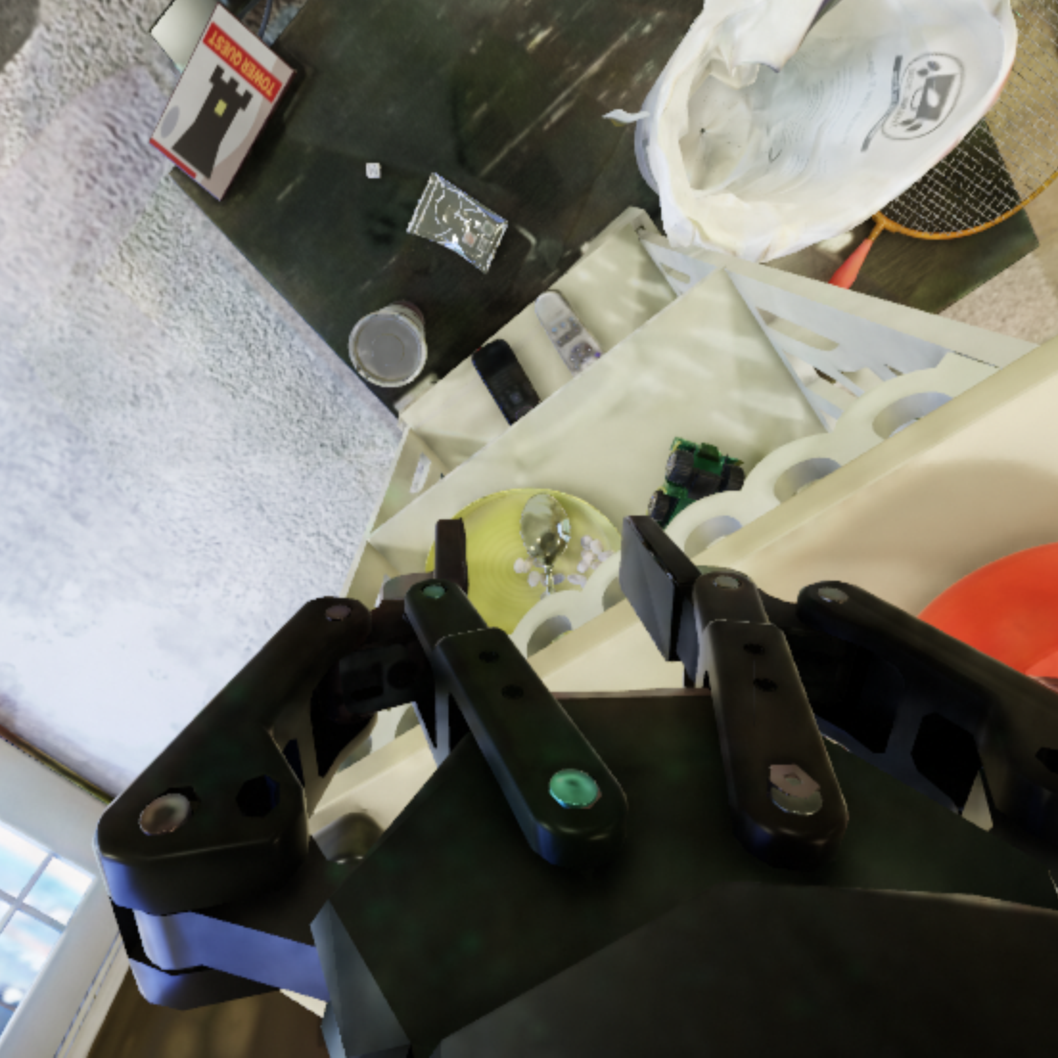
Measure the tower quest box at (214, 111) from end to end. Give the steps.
Actual span ≈ 17.9 cm
Opposite edges: (182, 169), (258, 36)
Span in pixels = √((258 − 182)² + (169 − 36)²) = 153 px
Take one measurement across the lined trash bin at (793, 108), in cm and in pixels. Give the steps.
Actual span ≈ 24.9 cm
Opposite edges: (655, 108), (990, 108)
Span in pixels = 990 − 655 = 335 px
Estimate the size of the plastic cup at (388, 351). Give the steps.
Actual span ≈ 10.0 cm
Opposite edges: (388, 305), (388, 386)
Span in pixels = 386 − 305 = 81 px
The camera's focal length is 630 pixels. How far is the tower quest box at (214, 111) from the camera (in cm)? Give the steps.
Distance from the camera = focal length × actual span / span in pixels = 630 × 17.9 / 153 = 73.7 cm
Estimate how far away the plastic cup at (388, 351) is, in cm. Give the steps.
Distance from the camera = focal length × actual span / span in pixels = 630 × 10.0 / 81 = 77.8 cm
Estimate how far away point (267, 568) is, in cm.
154.2
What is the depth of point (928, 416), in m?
0.18
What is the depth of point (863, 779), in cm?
8.3
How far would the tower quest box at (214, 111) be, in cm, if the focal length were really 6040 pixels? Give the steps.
Distance from the camera = focal length × actual span / span in pixels = 6040 × 17.9 / 153 = 706.6 cm
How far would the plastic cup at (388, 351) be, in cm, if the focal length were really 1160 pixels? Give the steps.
Distance from the camera = focal length × actual span / span in pixels = 1160 × 10.0 / 81 = 143.2 cm
